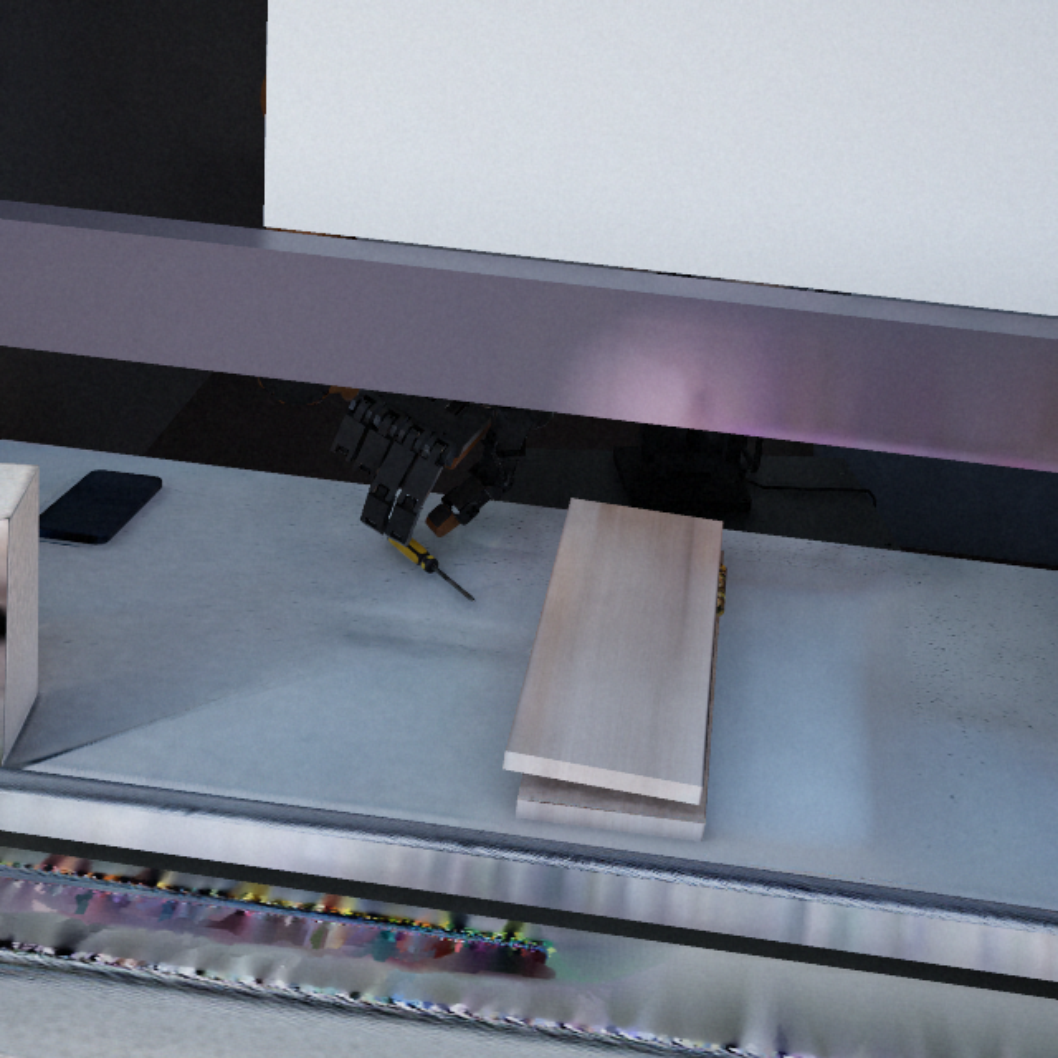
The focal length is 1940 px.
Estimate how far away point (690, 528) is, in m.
2.085
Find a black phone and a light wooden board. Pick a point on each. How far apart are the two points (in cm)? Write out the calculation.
Black phone: at (90, 519), depth ≈ 208.8 cm
Light wooden board: at (643, 574), depth ≈ 196.9 cm
Offset across the image ≈ 59.2 cm
Depth offset = 208.8 - 196.9 = 11.9 cm
Distance = √(offset across the image² + depth offset²) = √(59.2² + 11.9²) = 60.4 cm
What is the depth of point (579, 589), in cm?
192.2
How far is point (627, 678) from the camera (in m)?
1.770
